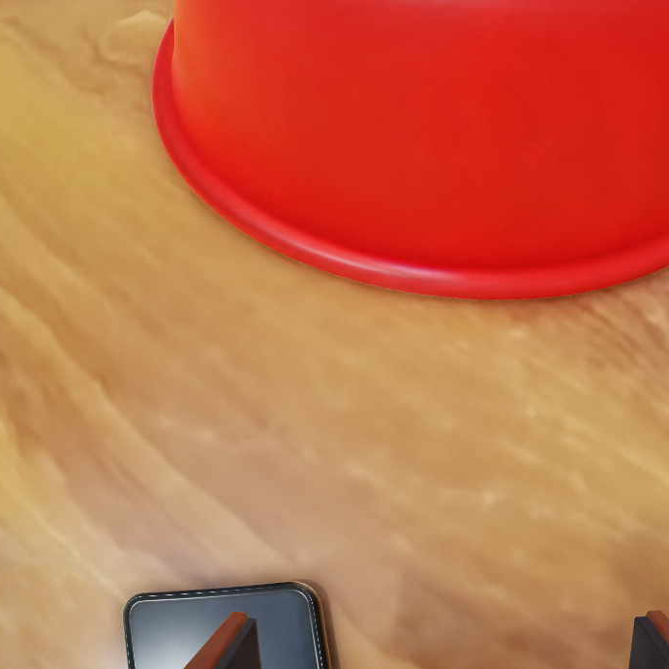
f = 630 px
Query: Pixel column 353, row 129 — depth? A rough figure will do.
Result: 24cm
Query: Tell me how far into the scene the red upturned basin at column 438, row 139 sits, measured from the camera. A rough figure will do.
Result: 23cm
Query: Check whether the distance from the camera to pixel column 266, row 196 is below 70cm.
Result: Yep
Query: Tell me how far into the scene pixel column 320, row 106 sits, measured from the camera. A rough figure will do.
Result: 24cm
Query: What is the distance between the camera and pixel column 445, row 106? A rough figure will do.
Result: 22cm
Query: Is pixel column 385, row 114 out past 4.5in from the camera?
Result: Yep
